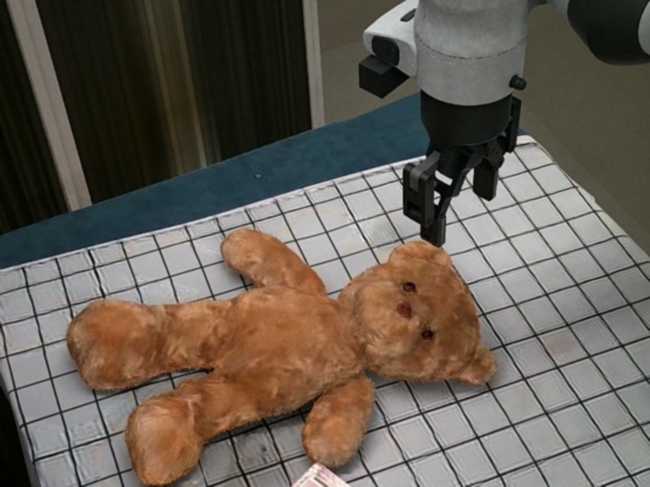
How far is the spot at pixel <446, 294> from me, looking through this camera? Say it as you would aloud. One thousand one hundred millimetres.
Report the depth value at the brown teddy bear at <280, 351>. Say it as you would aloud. One thousand seventy-six millimetres.
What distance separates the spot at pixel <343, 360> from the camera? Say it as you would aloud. One thousand eighty-four millimetres.
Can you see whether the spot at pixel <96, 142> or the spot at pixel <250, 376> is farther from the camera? The spot at pixel <96, 142>.
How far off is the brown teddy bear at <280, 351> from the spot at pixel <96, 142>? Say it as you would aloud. Seven hundred thirty-nine millimetres.
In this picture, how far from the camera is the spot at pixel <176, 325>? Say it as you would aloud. One thousand one hundred thirty-nine millimetres.
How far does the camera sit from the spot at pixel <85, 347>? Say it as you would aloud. One thousand one hundred seven millimetres.
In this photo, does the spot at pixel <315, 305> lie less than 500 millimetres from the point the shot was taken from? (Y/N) N.
